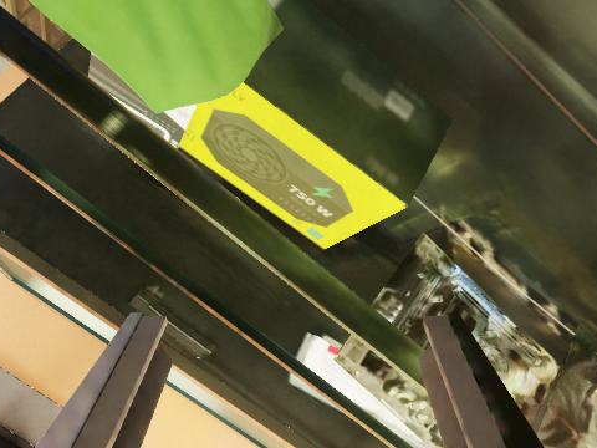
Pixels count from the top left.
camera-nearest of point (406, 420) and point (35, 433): Point (406, 420)
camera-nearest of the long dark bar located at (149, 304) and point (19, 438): The long dark bar located at (149, 304)
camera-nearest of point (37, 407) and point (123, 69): Point (123, 69)
